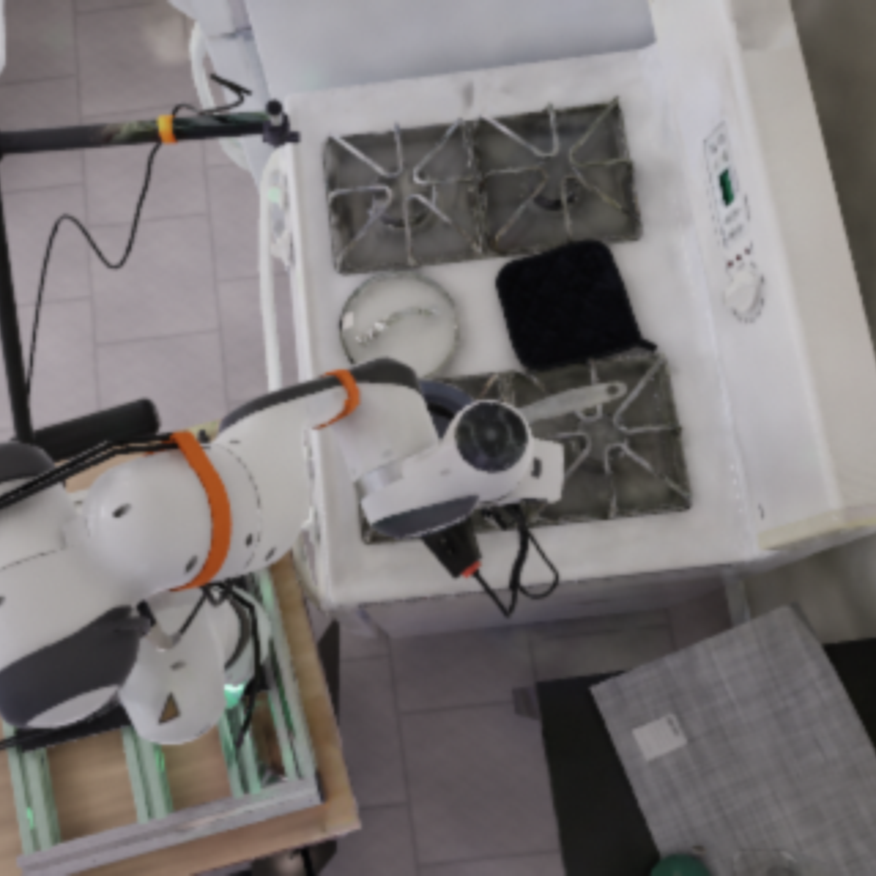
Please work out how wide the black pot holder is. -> ~0.17 metres.
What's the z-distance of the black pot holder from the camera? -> ~1.44 metres.
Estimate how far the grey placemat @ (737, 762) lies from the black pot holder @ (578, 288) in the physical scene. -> ~0.70 metres.
